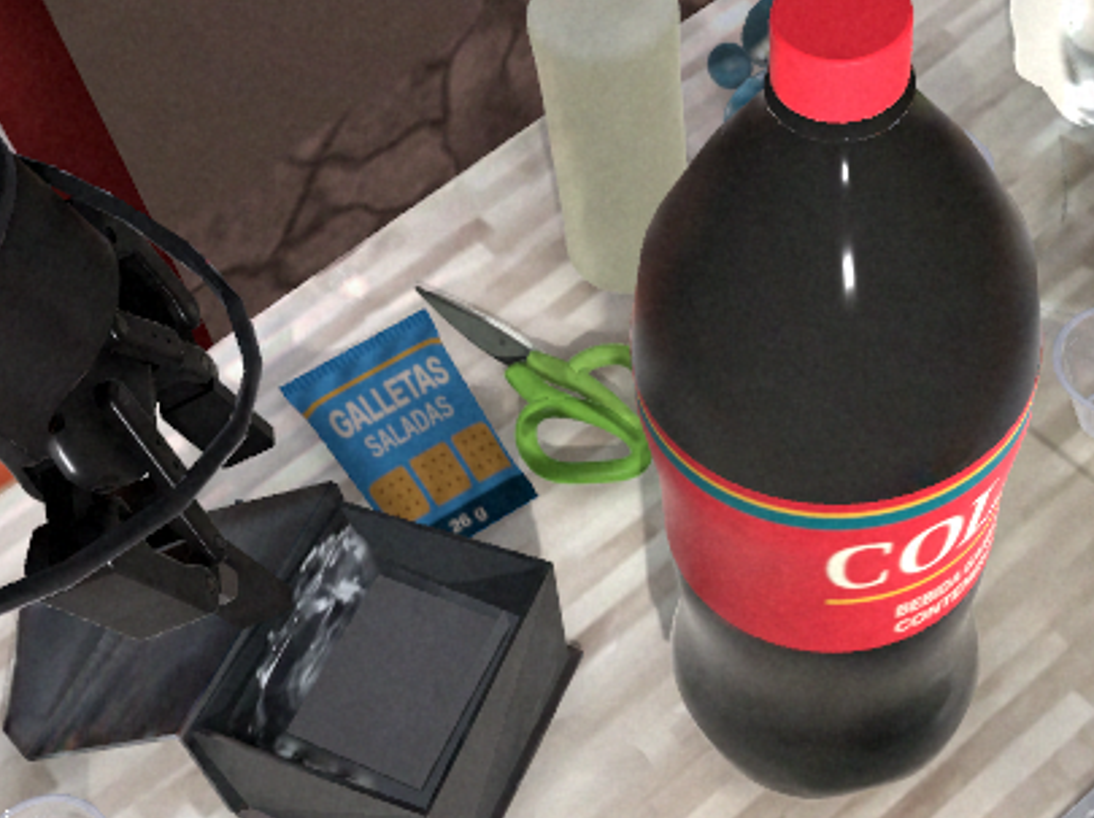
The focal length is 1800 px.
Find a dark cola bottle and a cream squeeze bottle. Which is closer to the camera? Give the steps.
Dark cola bottle: at (841, 519), depth ≈ 45.0 cm
Cream squeeze bottle: at (595, 136), depth ≈ 68.7 cm
Comparison: 45.0 < 68.7
Answer: dark cola bottle
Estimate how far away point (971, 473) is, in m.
0.449
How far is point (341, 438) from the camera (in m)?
0.735
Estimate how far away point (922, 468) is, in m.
0.438
